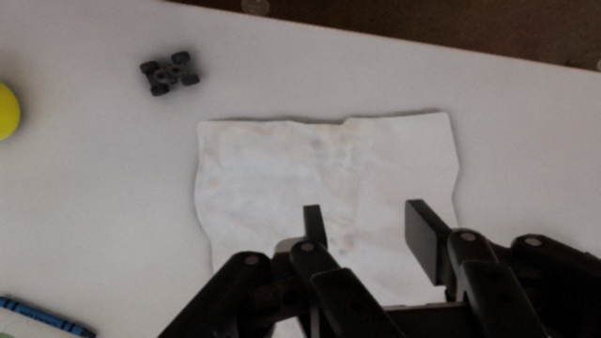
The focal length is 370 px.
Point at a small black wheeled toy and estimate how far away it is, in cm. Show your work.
Location: (157, 89)
Edges: (148, 80), (190, 66)
Size in the image = √((190 - 148)² + (80 - 66)²) = 44 px
Physical size ≈ 3.2 cm
Distance from the camera = focal length · physical size / size in the image = 370 · 3.2 / 44 = 26.9 cm
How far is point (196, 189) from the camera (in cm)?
30.0
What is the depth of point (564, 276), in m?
0.108
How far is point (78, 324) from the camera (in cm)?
33.4
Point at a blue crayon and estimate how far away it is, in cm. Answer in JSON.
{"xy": [51, 317], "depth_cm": 32.6}
